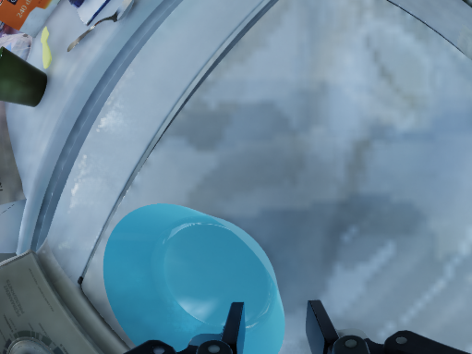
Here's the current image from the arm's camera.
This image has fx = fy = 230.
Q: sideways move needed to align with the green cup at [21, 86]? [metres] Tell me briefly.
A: About 0.344 meters to the left.
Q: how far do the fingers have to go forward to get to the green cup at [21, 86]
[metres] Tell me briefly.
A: Approximately 0.066 meters.
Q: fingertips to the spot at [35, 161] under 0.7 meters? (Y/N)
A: Y
